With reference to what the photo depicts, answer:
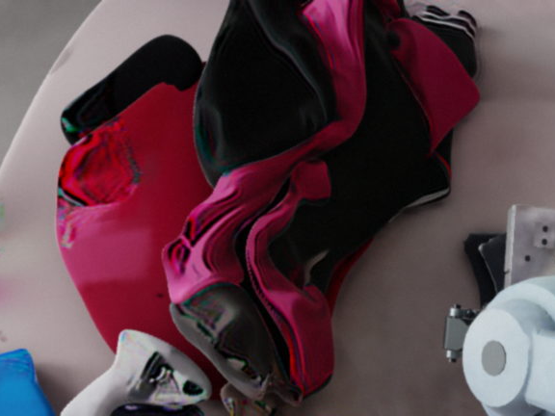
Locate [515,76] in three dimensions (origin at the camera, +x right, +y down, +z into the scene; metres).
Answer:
(0.266, -0.147, 1.212)

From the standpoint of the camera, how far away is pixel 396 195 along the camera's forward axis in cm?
104.0

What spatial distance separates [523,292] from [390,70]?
53.1 centimetres

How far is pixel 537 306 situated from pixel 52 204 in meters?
0.65

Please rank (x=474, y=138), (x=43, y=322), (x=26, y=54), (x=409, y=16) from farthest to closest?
(x=26, y=54)
(x=409, y=16)
(x=474, y=138)
(x=43, y=322)

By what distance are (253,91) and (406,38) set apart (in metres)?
0.21

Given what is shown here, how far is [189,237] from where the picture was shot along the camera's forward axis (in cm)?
88.3

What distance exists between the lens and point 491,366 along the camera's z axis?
22.75 inches

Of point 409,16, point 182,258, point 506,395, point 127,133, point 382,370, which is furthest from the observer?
point 409,16

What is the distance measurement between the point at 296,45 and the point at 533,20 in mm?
388

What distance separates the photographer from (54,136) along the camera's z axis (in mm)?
1181

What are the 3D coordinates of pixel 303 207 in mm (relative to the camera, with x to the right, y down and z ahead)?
(23, 0, 956)

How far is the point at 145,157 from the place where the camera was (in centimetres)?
104.0

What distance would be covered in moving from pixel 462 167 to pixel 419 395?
0.29 m

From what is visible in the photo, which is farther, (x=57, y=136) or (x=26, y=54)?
(x=26, y=54)

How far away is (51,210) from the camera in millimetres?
1103

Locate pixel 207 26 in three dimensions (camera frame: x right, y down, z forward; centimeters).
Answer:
(-8.3, -21.5, 128.9)

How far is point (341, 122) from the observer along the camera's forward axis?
1.00 metres

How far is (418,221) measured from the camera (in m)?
1.06

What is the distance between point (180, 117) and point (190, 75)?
70mm

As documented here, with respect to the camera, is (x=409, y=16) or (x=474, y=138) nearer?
(x=474, y=138)

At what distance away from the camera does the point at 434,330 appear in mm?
960

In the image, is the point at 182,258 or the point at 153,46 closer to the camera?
the point at 182,258
